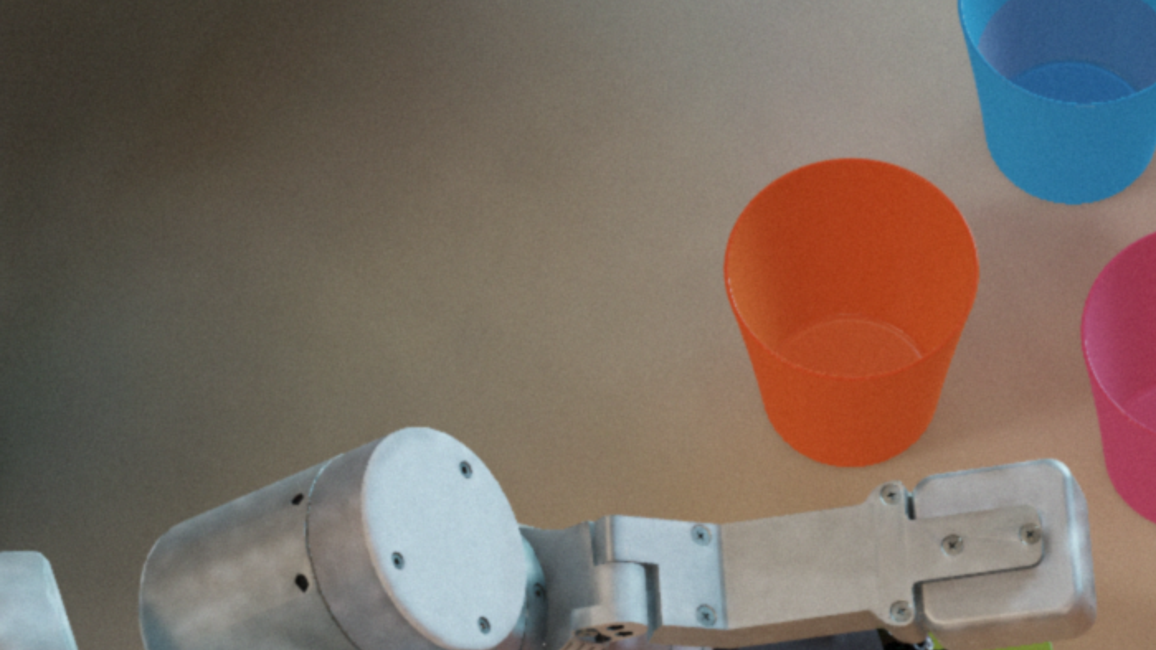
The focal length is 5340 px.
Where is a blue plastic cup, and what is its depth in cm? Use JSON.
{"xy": [1052, 78], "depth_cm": 170.3}
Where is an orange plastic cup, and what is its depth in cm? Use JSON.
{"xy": [852, 325], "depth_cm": 171.1}
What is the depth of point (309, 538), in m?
1.298
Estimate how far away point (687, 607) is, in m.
1.354
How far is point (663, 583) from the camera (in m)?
1.353
